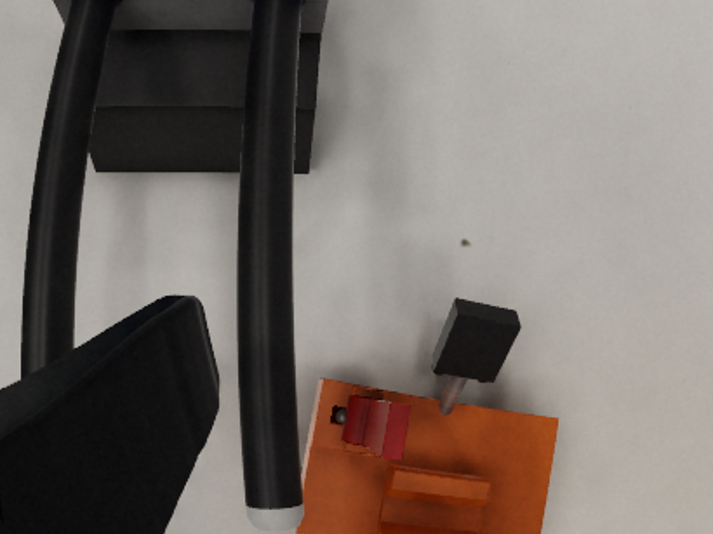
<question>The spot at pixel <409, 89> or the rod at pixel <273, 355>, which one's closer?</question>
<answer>The rod at pixel <273, 355>.</answer>
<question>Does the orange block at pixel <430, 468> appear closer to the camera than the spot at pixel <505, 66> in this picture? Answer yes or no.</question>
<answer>Yes.</answer>
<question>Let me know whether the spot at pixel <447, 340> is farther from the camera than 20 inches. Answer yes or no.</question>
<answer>No.</answer>
